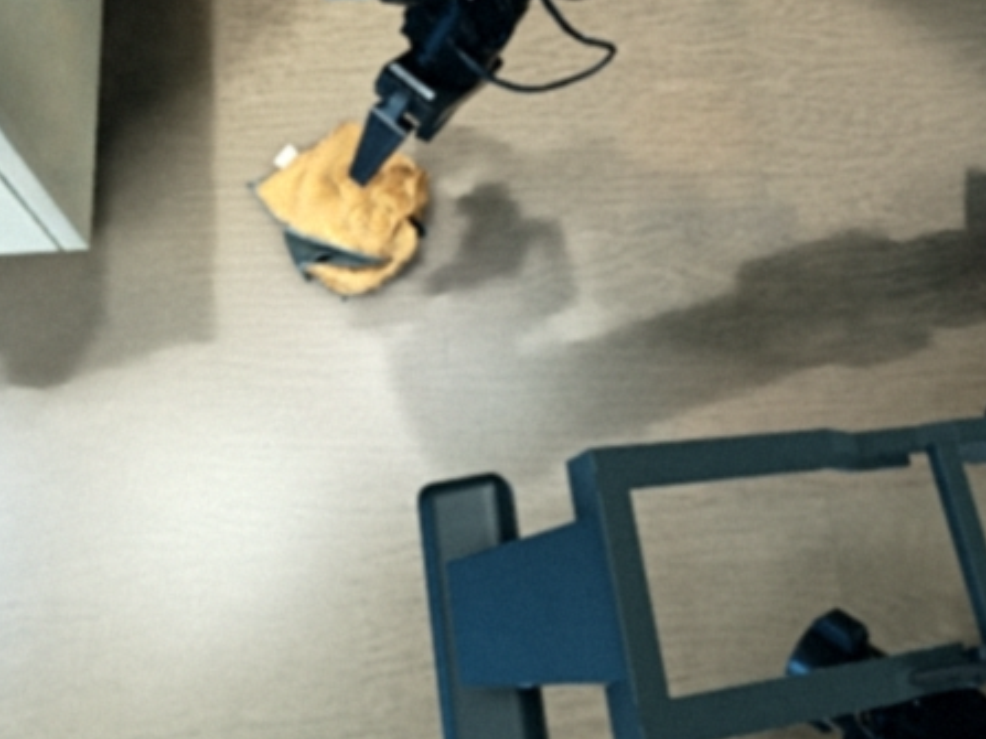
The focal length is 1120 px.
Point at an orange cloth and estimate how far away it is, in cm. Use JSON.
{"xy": [369, 215], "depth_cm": 91.8}
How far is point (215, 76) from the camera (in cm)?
100.3
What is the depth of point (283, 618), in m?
0.838
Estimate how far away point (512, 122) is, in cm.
101.2
